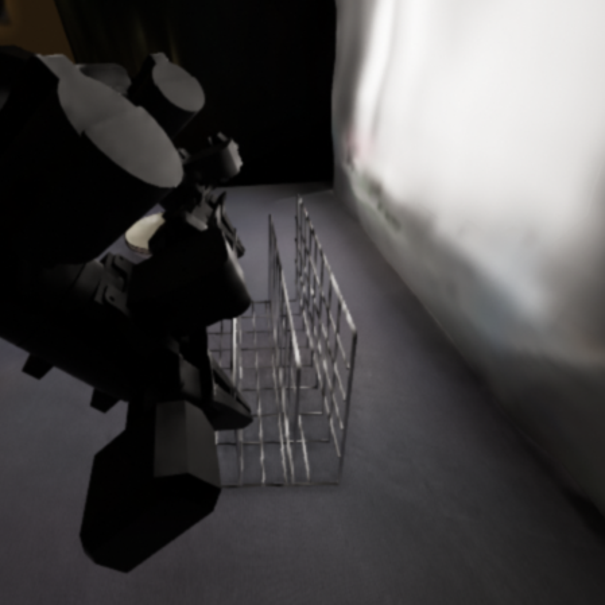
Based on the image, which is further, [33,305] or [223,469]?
[223,469]

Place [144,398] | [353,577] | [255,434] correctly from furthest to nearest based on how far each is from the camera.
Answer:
[255,434]
[353,577]
[144,398]

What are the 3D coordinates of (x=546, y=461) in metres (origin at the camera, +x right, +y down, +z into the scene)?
(0.197, 0.125, 0.403)

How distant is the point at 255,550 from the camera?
31.8 cm

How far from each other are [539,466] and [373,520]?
0.513 ft

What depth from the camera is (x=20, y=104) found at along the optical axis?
109 mm

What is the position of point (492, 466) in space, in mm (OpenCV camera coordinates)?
(151, 130, 394)

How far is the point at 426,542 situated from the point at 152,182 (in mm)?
333

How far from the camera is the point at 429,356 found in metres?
0.495

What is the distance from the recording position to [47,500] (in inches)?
12.66

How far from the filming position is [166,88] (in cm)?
29.5

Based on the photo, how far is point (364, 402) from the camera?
435 mm

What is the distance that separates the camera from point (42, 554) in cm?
29.3

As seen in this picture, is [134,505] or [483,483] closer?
[134,505]

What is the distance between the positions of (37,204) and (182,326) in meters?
0.092

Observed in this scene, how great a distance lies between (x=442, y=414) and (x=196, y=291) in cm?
33.0

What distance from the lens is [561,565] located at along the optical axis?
1.118 feet
